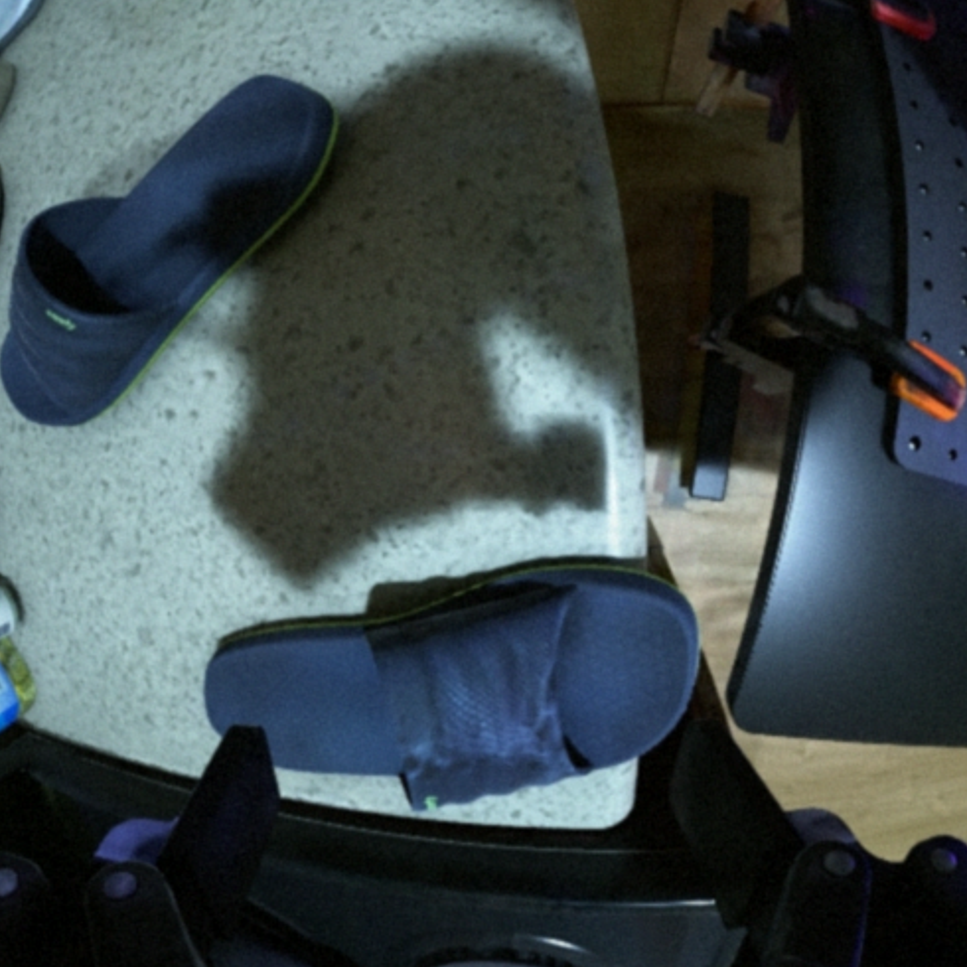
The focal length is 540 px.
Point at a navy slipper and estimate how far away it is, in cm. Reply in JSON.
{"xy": [587, 656], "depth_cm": 23.4}
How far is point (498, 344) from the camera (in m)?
0.221
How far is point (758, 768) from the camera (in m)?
1.163
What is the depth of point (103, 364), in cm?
23.7
